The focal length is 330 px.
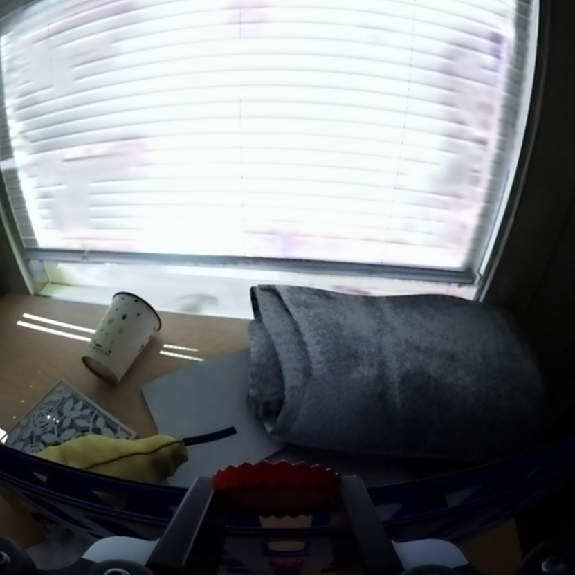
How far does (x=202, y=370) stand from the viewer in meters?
0.405

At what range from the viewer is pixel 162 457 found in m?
0.259

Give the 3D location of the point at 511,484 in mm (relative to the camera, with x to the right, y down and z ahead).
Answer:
(85, 75, 88)

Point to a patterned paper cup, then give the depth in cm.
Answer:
(124, 321), 39.7 cm

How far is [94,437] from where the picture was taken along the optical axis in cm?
25.5

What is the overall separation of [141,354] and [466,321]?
45.6 centimetres

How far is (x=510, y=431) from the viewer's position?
28.4 centimetres

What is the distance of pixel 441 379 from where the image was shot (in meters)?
0.316

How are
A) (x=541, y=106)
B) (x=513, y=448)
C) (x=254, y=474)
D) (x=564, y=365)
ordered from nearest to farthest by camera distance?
(x=254, y=474), (x=513, y=448), (x=541, y=106), (x=564, y=365)

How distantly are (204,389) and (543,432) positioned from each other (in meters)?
0.447

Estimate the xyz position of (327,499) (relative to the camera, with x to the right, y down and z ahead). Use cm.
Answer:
(1.0, 5.3, 6.9)

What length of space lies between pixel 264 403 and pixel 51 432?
0.912 feet

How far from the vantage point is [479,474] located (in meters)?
0.086

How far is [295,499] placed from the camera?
6.9cm

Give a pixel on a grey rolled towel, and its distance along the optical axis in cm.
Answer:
[475, 392], 30.7 cm

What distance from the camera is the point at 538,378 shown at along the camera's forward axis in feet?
1.164

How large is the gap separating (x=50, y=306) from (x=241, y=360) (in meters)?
0.409

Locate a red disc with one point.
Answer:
(295, 497)

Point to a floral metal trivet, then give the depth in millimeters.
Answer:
(64,436), 280 millimeters

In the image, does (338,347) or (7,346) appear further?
(7,346)

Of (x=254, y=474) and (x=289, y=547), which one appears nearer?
(x=254, y=474)
